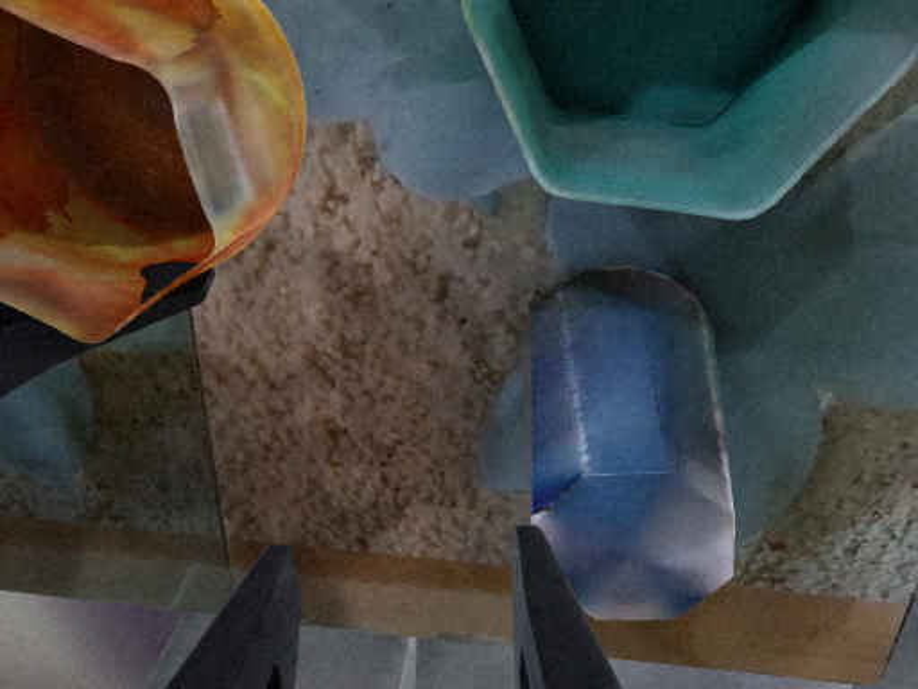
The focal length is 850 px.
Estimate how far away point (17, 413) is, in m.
0.403
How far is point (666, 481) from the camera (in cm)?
23.3
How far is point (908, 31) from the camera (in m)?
0.199
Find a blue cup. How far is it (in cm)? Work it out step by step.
Position in the image: (599, 438)
Opposite edges: (527, 451), (726, 436)
Size in the image = √((726 − 527)² + (451 − 436)²) = 200 px
True size ≈ 6.2 cm
Depth = focal length × true size ÷ size in the image = 850 × 6.2 ÷ 200 = 26.4 cm
